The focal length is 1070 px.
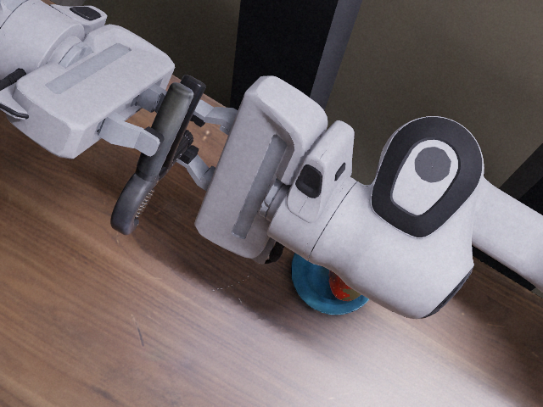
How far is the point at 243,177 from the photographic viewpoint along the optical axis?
1.005 meters

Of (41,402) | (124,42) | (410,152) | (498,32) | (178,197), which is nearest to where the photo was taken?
(410,152)

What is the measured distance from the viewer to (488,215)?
3.497ft

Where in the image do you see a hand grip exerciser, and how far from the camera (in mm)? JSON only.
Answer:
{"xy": [137, 198], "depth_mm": 948}

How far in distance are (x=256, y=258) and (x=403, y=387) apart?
0.244 m

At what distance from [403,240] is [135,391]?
1.236 feet

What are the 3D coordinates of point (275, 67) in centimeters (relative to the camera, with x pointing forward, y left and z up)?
(169.5, -0.6, 21.5)

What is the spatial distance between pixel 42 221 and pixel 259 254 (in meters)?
0.281

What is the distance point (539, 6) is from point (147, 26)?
839 millimetres

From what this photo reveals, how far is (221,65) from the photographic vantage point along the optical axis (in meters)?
2.217

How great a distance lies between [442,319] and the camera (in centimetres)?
121.3

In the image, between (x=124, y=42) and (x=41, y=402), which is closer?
(x=124, y=42)

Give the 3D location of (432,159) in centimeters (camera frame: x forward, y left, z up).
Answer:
(95.0, -14.2, 3.9)

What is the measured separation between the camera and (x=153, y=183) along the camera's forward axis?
3.156ft

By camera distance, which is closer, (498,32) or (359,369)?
(359,369)

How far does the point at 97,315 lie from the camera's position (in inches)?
46.63

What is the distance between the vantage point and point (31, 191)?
121.8 cm

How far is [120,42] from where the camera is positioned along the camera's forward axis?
39.76 inches
